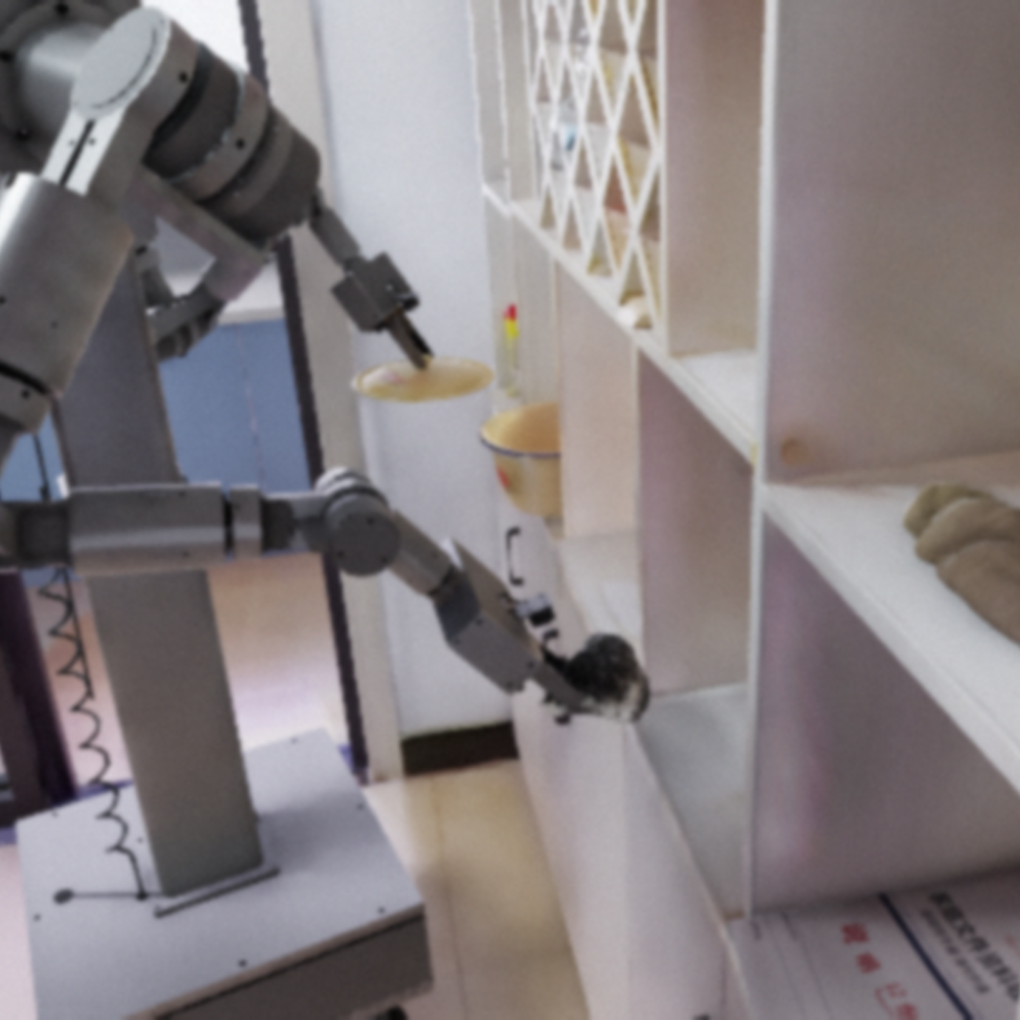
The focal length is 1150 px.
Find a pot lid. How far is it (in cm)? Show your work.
Position in the image: (457, 381)
Endpoints: (354, 378), (492, 378)
Span in pixels = 492 - 354 = 138 px
Actual span: about 22.4 cm
Depth = focal length * actual span / span in pixels = 1150 * 22.4 / 138 = 186.7 cm
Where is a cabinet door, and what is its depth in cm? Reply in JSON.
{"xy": [599, 876], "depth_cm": 163.4}
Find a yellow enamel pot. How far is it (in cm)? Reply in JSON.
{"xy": [536, 488], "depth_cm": 169.2}
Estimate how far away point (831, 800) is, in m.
0.93
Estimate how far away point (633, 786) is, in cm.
130.3
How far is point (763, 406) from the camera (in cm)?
78.1
